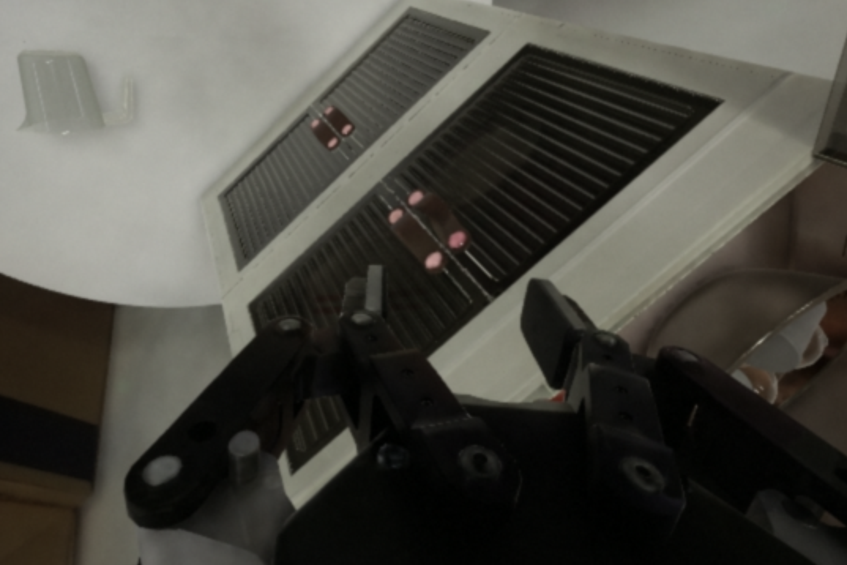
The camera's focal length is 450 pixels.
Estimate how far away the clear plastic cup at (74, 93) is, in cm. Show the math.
Real span ≈ 9.4 cm
Edges: (74, 50), (74, 133)
Apparent span = 133 − 50 = 83 px
Distance = focal length × real span ÷ apparent span = 450 × 9.4 ÷ 83 = 51.0 cm
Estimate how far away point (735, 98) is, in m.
0.287
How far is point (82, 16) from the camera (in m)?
0.545
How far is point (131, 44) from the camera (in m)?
0.579
